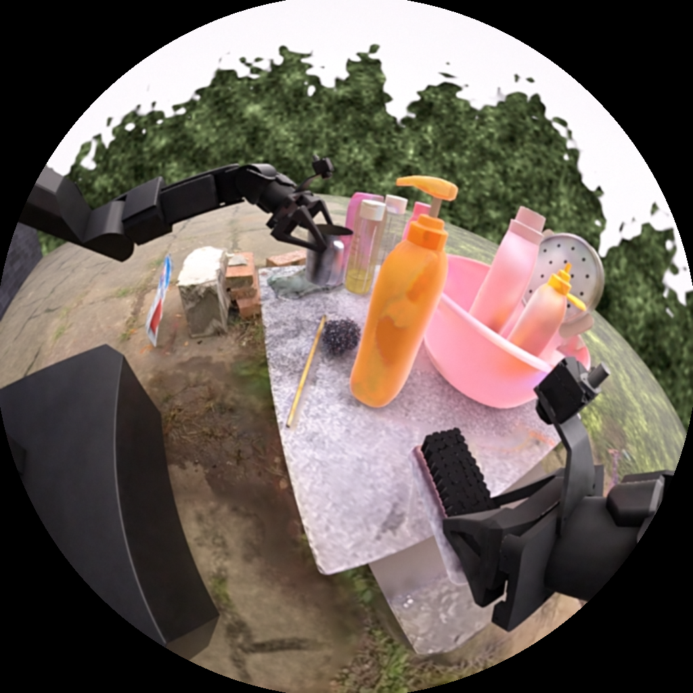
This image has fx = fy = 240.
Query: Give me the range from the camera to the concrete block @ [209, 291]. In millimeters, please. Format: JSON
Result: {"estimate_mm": 647}
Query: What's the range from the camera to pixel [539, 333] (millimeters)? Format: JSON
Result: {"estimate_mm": 264}
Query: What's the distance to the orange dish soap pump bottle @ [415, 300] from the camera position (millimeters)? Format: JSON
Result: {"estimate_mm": 200}
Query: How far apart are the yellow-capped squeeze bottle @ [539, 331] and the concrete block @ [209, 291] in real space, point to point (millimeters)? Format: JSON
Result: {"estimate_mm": 801}
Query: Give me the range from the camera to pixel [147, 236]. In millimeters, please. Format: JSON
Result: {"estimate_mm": 307}
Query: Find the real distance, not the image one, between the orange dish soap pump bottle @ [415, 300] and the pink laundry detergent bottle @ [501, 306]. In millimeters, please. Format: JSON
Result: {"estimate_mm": 205}
